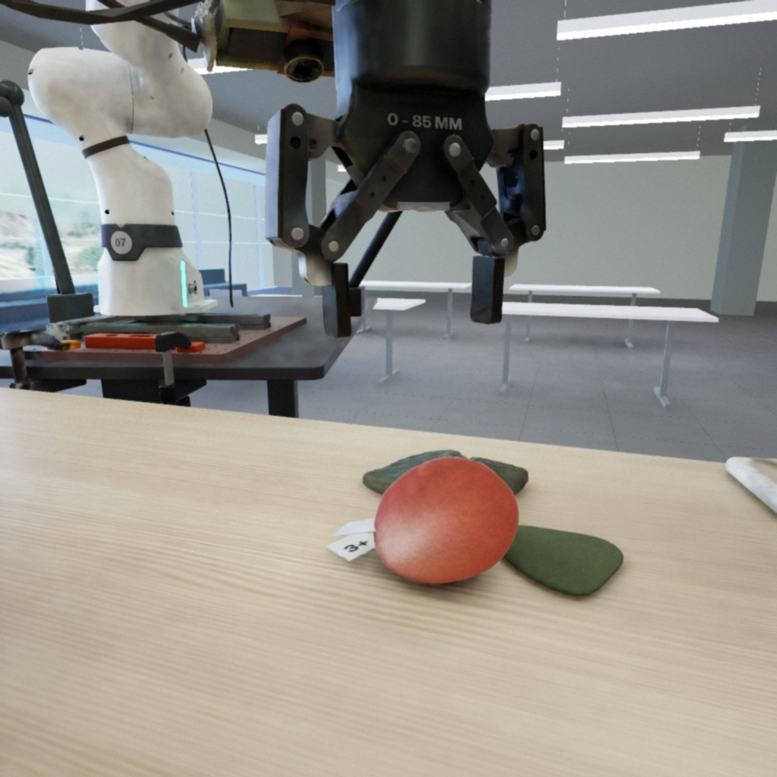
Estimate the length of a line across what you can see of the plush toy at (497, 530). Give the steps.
Real span ≈ 14.5 cm
Edges: (379, 501), (622, 562)
Span in pixels = sqrt((622 - 379)^2 + (562 - 501)^2) = 251 px
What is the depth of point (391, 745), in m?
0.21
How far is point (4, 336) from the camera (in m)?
0.74
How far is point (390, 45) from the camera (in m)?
0.24
